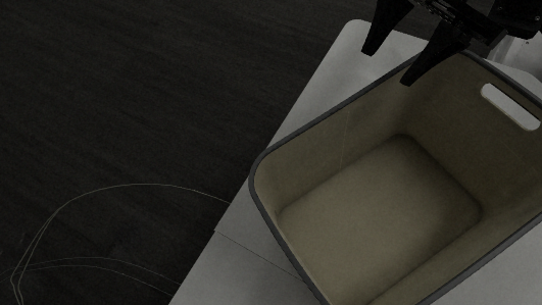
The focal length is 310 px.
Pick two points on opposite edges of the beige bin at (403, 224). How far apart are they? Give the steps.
Actual size ≈ 38.1 cm
Edges: (292, 265), (536, 96)
Size in the image = √((536 − 292)² + (265 − 96)²) = 297 px
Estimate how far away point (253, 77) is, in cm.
165.1
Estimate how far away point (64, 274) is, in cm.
137.6
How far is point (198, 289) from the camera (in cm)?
56.0
